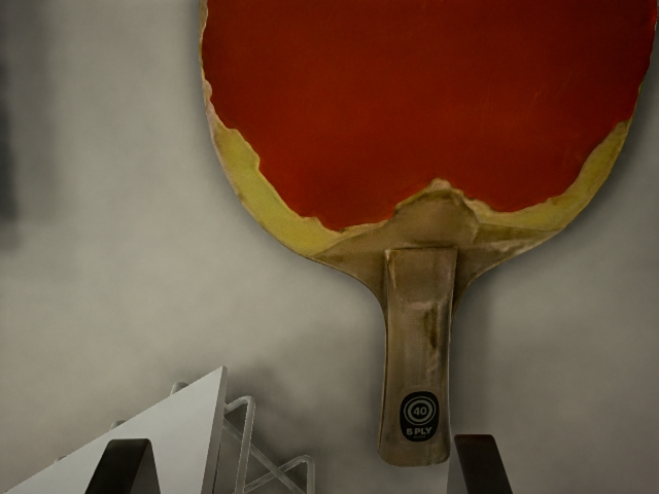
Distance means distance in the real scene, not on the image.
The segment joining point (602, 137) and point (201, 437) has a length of 0.170 m.
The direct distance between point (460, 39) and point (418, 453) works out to 0.167 m.
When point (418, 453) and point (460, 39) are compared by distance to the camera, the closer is point (460, 39).
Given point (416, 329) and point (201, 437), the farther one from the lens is point (416, 329).
